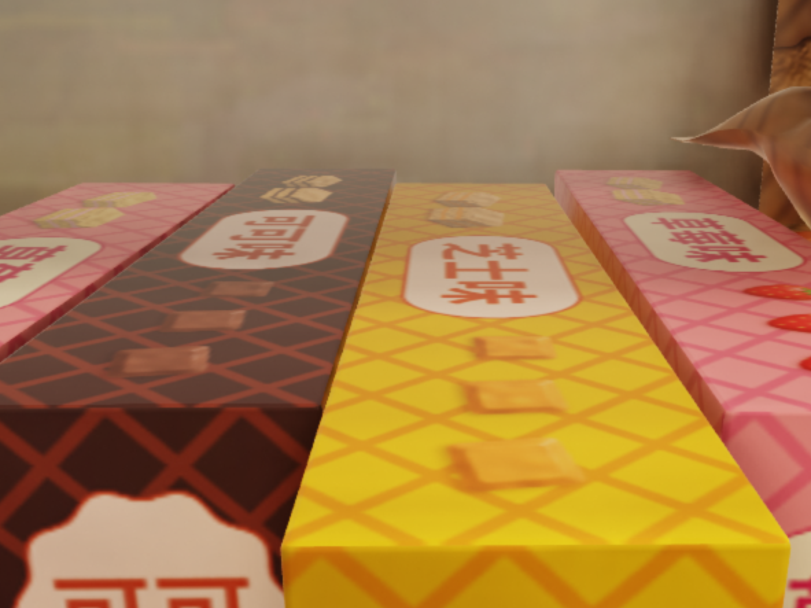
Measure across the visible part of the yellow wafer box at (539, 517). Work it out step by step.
True size ~ 3.9 cm
Edges: (289, 517), (773, 517)
Size in the image = 773 - 289 = 484 px
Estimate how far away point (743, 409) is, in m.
0.103
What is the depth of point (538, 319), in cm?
13.5
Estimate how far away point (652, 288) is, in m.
0.152
